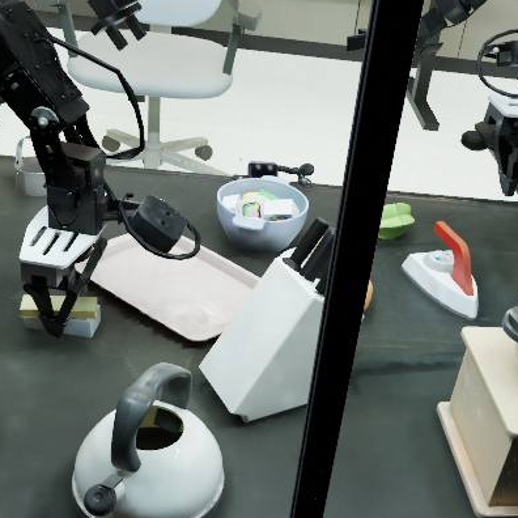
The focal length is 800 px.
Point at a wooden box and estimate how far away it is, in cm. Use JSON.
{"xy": [516, 476], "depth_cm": 69.3}
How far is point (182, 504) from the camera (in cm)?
63.2
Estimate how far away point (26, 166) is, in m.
1.099
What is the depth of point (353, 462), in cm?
74.8
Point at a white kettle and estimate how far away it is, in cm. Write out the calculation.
Location: (179, 483)
Opposite edges: (72, 487), (211, 433)
Apparent span = sqrt((211 - 72)^2 + (487 - 433)^2) = 149 px
True span: about 11.9 cm
Depth = focal length * true span / apparent span = 800 * 11.9 / 149 = 63.9 cm
